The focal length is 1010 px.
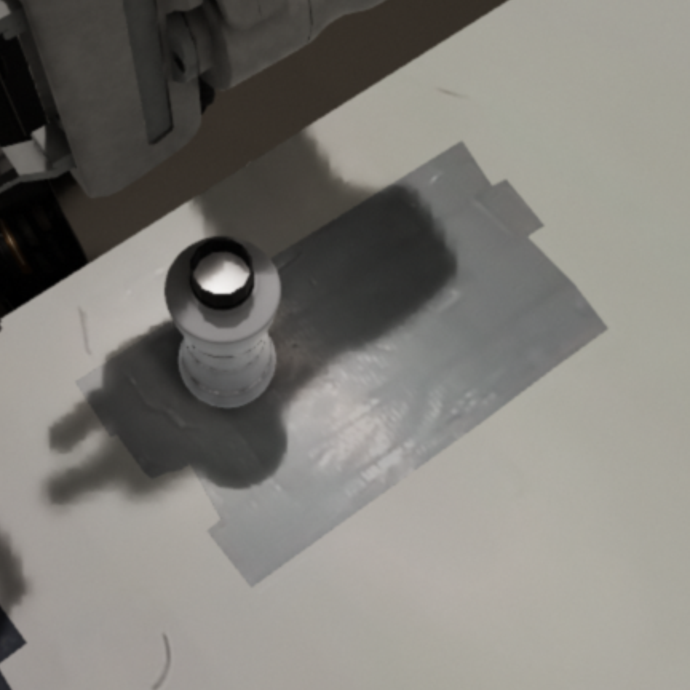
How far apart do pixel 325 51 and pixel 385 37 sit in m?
0.109

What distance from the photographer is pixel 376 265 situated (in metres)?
0.749

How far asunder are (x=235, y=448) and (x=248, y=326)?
15.7 centimetres

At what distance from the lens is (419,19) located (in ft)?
5.731

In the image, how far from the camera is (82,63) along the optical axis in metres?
0.440

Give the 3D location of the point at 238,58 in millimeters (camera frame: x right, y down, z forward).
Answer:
(-49, -132, 467)

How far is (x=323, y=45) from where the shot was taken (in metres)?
1.713

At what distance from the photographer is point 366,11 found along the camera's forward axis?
1.742 meters

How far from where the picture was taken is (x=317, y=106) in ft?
5.491

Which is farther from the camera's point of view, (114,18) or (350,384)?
(350,384)

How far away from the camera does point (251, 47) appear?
0.467 m

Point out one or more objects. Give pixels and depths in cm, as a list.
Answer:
- white bottle [221,323]: 55.8 cm

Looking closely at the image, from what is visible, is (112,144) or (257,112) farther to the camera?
(257,112)

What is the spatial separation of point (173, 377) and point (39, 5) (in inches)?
13.75

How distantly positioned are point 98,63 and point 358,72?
1304 millimetres

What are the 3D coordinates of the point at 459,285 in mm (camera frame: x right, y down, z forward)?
(85, -44, 750)

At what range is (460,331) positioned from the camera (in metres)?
0.738

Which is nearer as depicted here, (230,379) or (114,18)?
(114,18)
